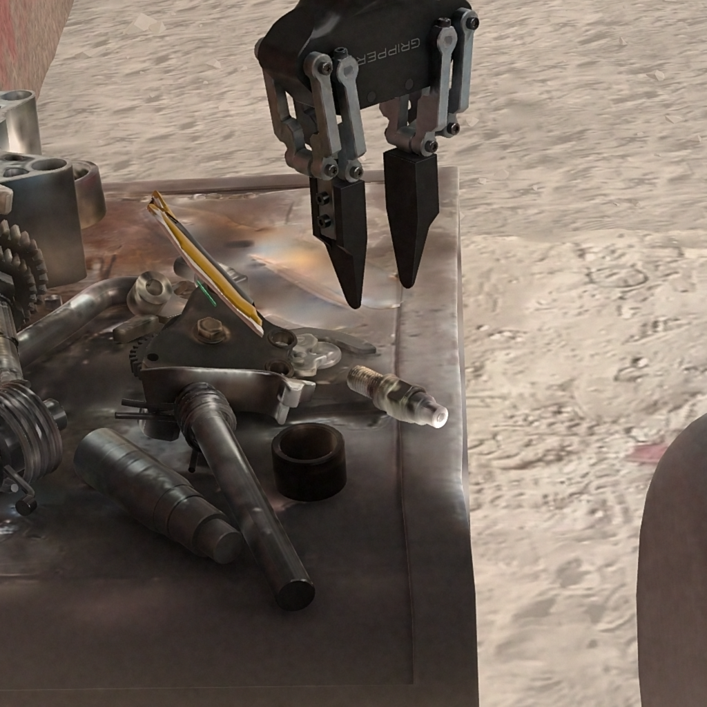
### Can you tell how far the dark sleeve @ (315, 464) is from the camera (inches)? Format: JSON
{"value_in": 29.2}

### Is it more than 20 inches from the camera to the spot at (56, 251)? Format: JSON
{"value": true}

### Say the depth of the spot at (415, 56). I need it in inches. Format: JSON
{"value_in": 29.1}

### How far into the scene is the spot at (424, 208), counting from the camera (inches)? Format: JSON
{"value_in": 30.4}

